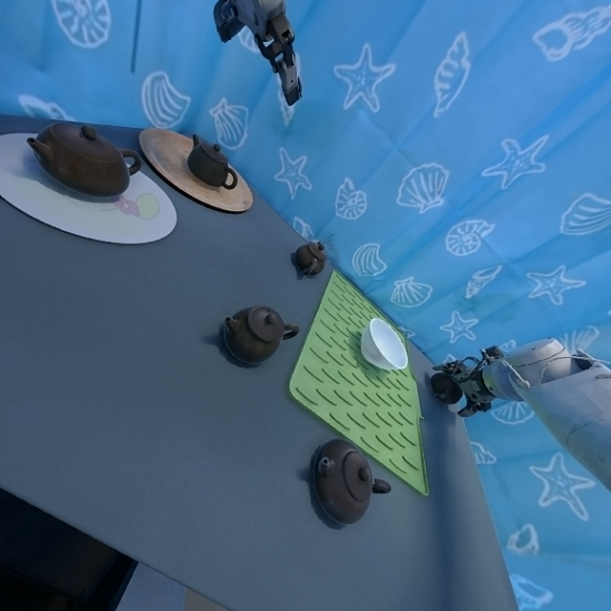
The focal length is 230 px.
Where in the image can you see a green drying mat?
(380, 393)

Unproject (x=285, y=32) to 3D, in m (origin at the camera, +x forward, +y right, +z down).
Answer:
(0.284, -0.025, -0.342)

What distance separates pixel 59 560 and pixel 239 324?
594 millimetres

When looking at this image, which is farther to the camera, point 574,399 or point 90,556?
point 90,556

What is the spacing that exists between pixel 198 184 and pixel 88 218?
22.7 cm

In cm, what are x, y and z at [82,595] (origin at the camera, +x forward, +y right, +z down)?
(40.9, -40.2, 52.3)

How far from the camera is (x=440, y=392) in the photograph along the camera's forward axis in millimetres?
573

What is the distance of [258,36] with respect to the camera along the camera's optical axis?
0.289 metres

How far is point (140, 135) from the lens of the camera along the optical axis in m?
0.405

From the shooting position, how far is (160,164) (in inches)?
16.05

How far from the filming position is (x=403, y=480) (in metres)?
0.351

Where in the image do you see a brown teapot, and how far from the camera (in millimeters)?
(438,382), 582 millimeters

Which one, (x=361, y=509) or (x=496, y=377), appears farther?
(x=496, y=377)

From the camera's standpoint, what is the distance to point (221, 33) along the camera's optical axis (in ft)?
1.083

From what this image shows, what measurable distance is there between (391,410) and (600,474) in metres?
0.245

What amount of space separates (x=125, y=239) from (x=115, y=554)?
61.9 centimetres

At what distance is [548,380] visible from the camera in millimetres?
359

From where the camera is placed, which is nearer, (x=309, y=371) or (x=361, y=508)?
(x=361, y=508)

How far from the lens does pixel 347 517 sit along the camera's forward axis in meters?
0.241
